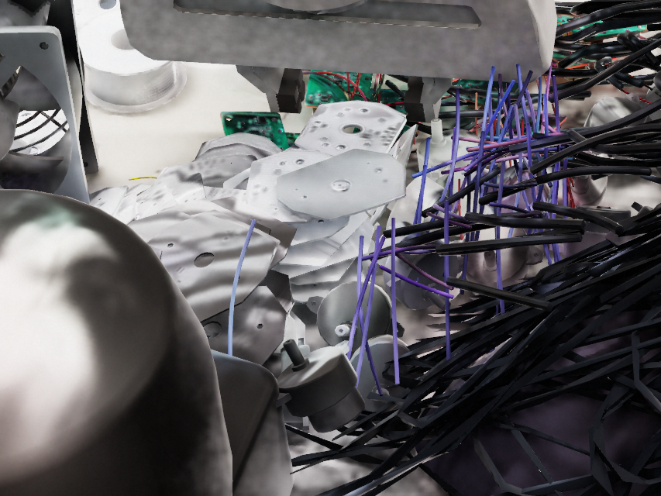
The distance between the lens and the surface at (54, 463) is 71 cm.
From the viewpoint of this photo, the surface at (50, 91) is 98 cm away.
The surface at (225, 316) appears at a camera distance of 93 cm.
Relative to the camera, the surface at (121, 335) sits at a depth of 74 cm.
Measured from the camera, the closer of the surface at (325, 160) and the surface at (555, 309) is the surface at (555, 309).
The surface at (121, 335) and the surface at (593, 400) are 21 cm apart.
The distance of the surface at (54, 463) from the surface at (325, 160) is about 33 cm.
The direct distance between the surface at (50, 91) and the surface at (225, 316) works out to 14 cm.
